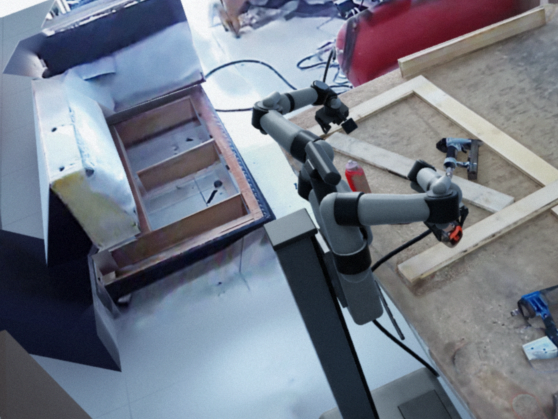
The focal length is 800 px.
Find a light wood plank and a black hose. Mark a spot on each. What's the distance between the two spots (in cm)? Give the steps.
Light wood plank: pixel (472, 39), depth ≈ 328.3 cm
Black hose: pixel (381, 328), depth ≈ 271.2 cm
Difference in the image plane ≈ 118.4 cm
Depth difference = 328.3 − 271.2 = 57.1 cm
Total distance = √(difference in the image plane² + depth difference²) = √(118.4² + 57.1²) = 131.4 cm
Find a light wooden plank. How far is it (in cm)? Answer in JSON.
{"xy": [372, 157], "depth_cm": 288.4}
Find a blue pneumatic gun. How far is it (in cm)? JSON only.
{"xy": [548, 346], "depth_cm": 205.1}
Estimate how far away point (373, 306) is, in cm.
229.7
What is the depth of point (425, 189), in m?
2.071
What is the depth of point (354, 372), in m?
2.480
